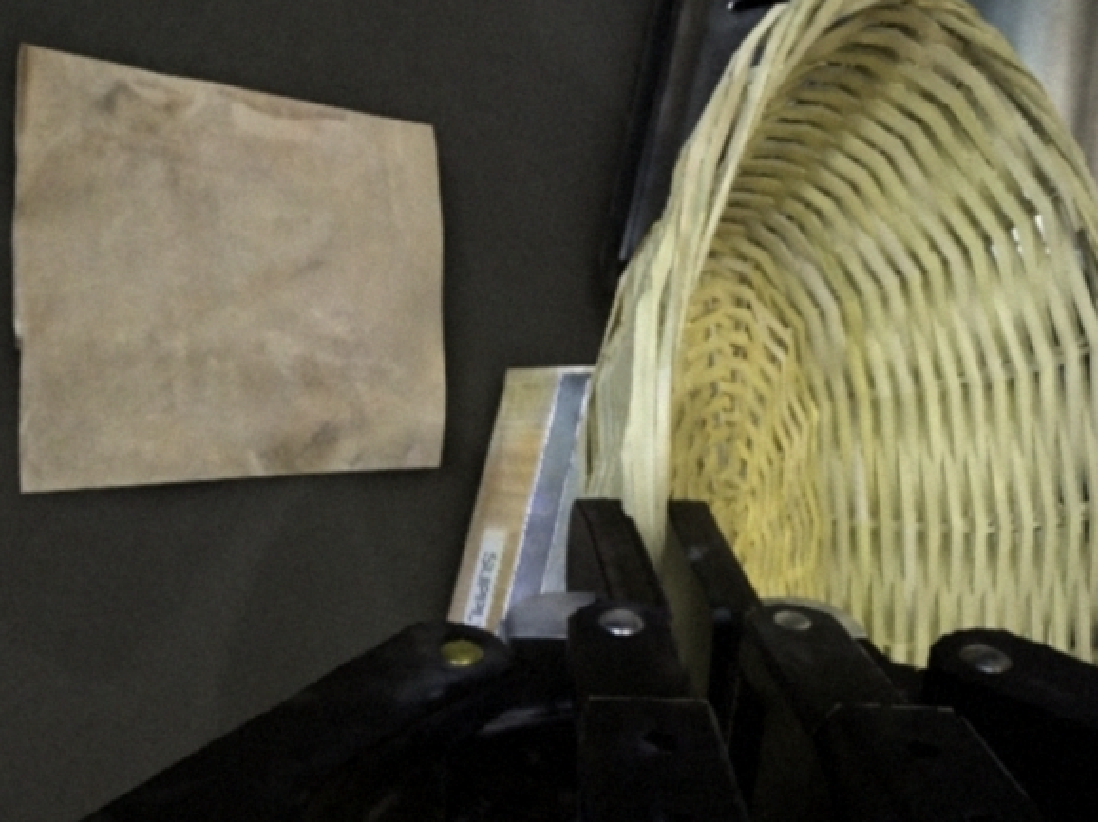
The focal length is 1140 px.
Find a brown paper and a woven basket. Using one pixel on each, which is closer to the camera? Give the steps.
Brown paper: pixel (194, 346), depth ≈ 36.1 cm
Woven basket: pixel (869, 429), depth ≈ 26.6 cm
Depths: 26.6 < 36.1
Closer: woven basket
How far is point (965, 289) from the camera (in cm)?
25.3
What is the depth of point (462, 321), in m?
0.445
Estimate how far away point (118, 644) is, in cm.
35.1
